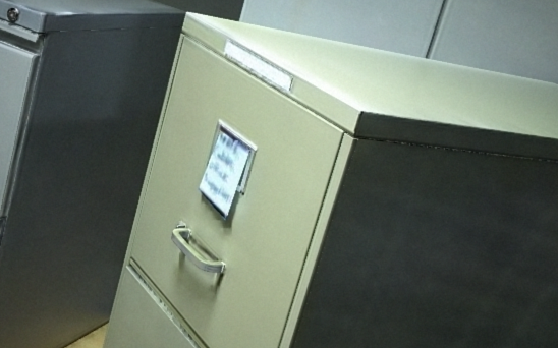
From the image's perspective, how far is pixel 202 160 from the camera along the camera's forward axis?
1.075 meters

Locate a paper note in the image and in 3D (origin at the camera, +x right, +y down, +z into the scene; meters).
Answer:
(229,152), at (-0.055, -0.024, 1.021)

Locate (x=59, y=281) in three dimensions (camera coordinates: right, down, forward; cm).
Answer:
(-40.7, 19.9, 171.0)

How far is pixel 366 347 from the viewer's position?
97.3 centimetres

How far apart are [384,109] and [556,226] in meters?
0.313

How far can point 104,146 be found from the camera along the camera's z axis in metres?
1.677

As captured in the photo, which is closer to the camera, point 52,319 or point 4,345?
point 4,345

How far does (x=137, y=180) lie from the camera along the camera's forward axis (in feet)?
6.081

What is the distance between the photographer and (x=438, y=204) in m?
0.946

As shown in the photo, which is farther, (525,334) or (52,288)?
(52,288)

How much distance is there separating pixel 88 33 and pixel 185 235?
54.6 cm

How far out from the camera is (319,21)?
5.683ft

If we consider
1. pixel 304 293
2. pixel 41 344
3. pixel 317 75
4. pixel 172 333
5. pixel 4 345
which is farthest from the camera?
pixel 41 344

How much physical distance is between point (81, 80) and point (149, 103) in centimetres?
26.0

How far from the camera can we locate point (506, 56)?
63.33 inches

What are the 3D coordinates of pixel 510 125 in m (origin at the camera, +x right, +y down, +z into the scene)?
(0.254, -0.053, 1.000)

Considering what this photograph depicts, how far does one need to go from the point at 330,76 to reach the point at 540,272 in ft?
1.158

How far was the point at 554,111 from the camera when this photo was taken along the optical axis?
47.61 inches
